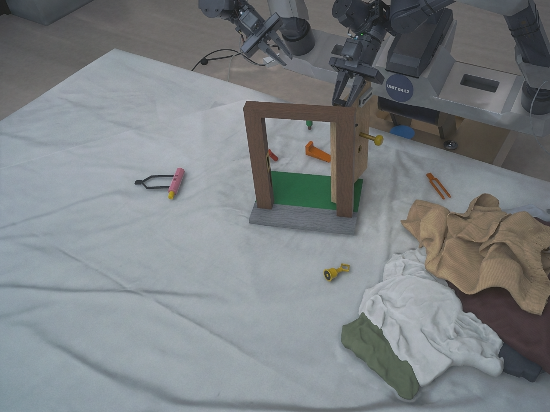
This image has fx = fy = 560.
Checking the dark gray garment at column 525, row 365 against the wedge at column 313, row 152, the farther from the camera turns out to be the wedge.
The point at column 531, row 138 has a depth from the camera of 2.09 m.
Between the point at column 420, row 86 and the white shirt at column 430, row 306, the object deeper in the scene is the point at column 420, row 86.
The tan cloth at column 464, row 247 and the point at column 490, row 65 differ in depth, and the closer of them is the tan cloth at column 464, row 247.
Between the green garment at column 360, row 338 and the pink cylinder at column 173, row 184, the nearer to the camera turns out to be the green garment.
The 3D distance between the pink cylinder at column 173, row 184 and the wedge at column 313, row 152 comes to 0.37 m.
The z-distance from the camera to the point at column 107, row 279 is 1.24 m.
